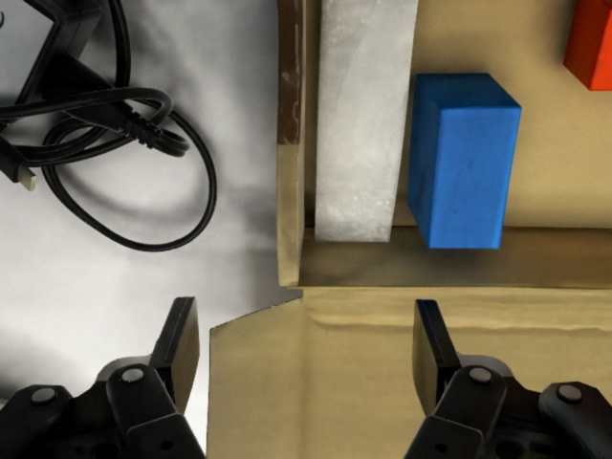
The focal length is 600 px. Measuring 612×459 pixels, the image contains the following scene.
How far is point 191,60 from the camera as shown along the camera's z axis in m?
0.241

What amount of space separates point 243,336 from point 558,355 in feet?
0.421

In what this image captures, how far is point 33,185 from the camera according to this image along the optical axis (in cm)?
22.3

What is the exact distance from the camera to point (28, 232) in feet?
0.938

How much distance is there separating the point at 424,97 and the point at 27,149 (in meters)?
0.157

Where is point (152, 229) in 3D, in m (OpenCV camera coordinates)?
(-0.072, 0.000, 0.284)

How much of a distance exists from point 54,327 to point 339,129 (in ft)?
0.619

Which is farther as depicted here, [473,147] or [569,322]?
[569,322]

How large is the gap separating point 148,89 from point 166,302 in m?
0.127

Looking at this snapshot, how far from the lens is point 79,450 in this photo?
0.133m

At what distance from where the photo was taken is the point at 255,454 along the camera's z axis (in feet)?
0.788

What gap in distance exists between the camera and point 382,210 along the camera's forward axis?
257 mm

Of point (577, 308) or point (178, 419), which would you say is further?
point (577, 308)

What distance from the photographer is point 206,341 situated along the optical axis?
1.051 feet

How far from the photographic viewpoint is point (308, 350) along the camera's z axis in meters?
0.248

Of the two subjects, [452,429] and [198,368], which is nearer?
[452,429]

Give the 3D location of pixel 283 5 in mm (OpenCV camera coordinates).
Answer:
(-7, -68, 183)
